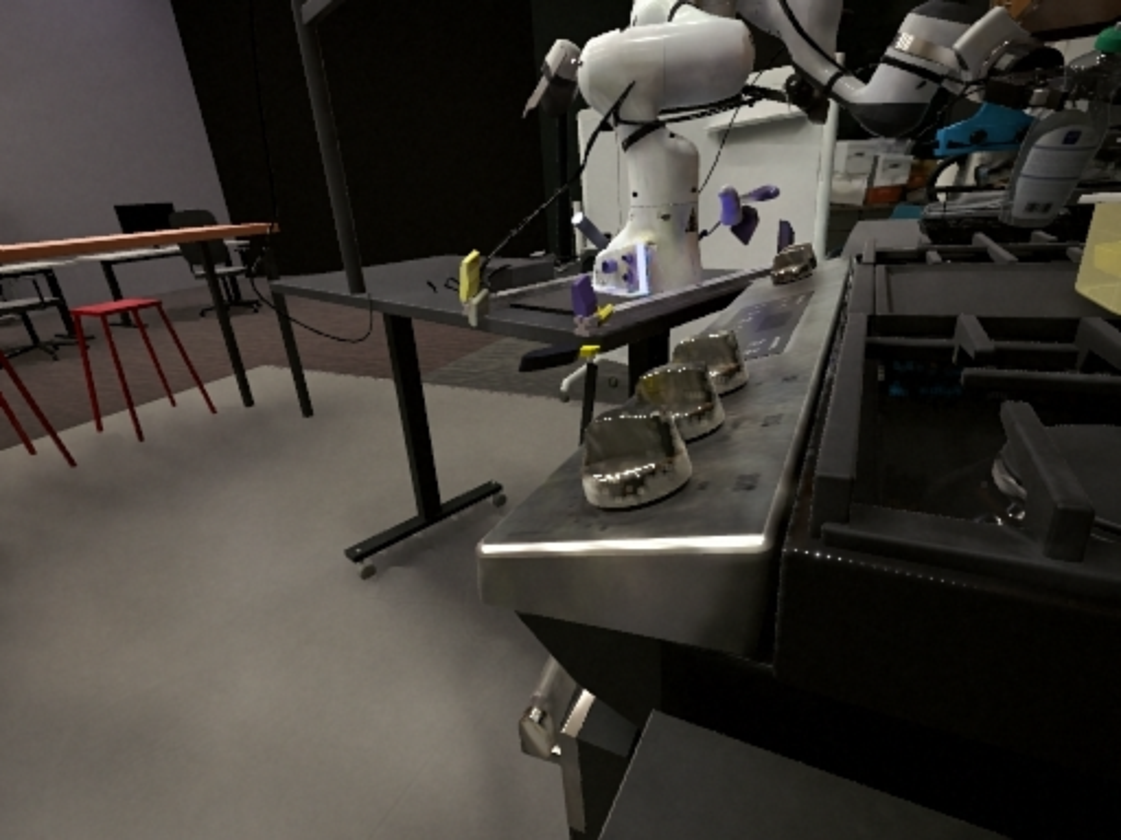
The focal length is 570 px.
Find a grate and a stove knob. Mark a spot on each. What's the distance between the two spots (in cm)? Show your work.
Grate: at (1056, 523), depth ≈ 15.8 cm
Stove knob: at (616, 475), depth ≈ 24.0 cm
Gap across the image ≈ 11.5 cm
Depth gap = 24.0 − 15.8 = 8.2 cm
Total distance = √(gap across the image² + depth gap²) = √(11.5² + 8.2²) = 14.1 cm
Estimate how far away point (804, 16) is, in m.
0.948
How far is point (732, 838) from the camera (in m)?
0.180
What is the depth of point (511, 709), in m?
1.254
